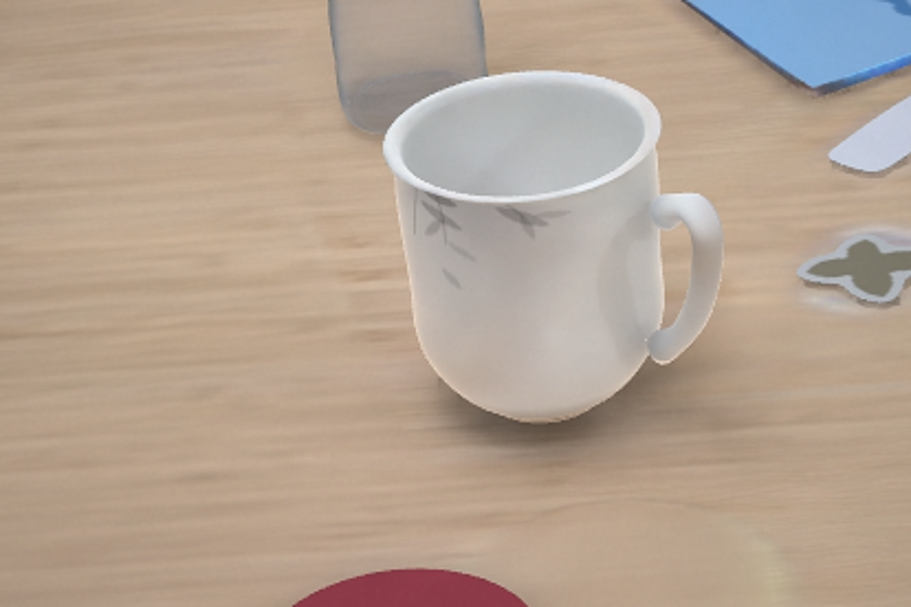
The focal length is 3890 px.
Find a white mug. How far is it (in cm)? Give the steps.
Pixel: (529, 258)
Edge pixels: (531, 72), (592, 406)
Apparent size = sqrt((592 - 531)^2 + (406 - 72)^2) = 340 px
True size ≈ 11.9 cm
Depth = focal length * true size / apparent size = 3890 * 11.9 / 340 = 136.2 cm
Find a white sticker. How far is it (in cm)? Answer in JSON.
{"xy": [903, 122], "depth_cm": 150.9}
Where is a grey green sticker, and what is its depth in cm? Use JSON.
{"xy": [859, 265], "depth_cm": 142.0}
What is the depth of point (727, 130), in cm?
151.9
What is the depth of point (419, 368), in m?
1.389
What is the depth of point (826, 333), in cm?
138.7
